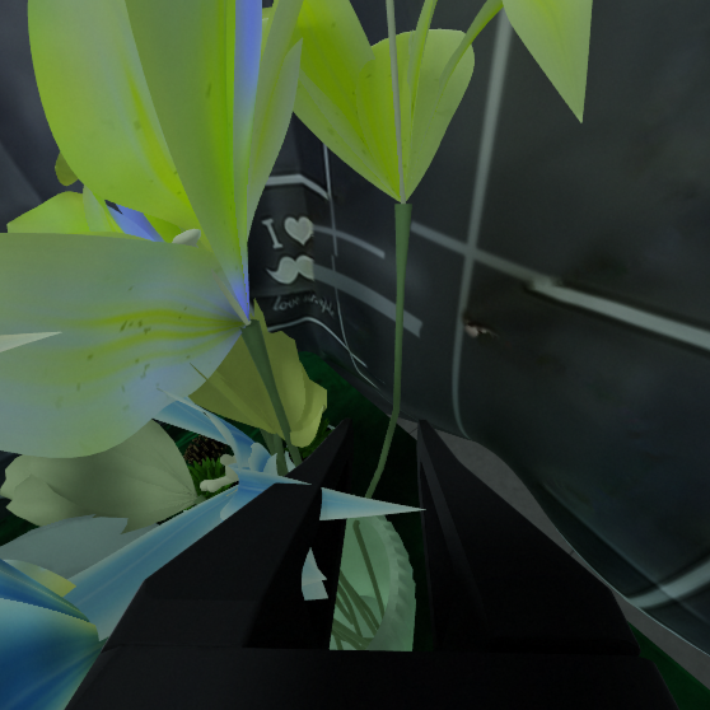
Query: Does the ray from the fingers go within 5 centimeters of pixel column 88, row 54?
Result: No
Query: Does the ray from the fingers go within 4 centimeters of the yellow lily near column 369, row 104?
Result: No
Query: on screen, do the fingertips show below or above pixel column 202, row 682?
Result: Above
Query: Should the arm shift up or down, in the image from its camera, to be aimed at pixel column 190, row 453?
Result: down
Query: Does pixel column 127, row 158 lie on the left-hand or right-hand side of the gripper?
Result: left
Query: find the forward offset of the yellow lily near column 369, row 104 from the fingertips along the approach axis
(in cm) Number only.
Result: 2.7
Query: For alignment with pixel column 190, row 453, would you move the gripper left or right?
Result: left
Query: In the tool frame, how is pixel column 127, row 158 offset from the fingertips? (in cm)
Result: left by 6.7, up by 8.6 and forward by 0.9
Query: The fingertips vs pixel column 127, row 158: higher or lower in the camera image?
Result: Lower
